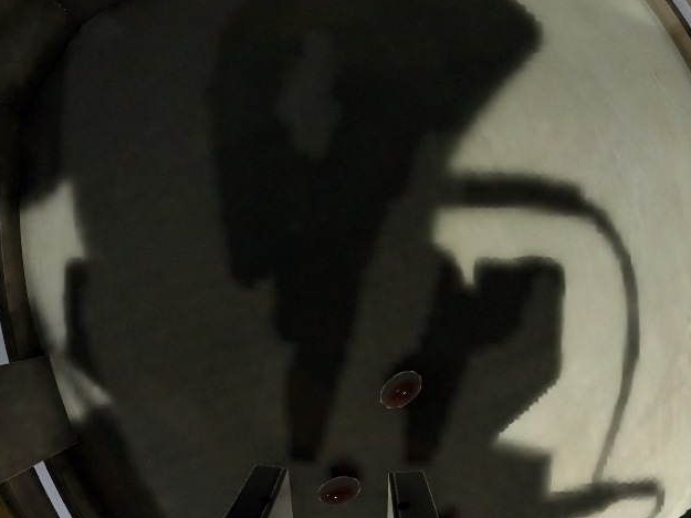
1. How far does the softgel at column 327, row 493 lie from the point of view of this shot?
6.9 centimeters
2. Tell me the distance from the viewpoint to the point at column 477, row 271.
7.7 centimeters
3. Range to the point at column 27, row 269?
8.5 centimeters
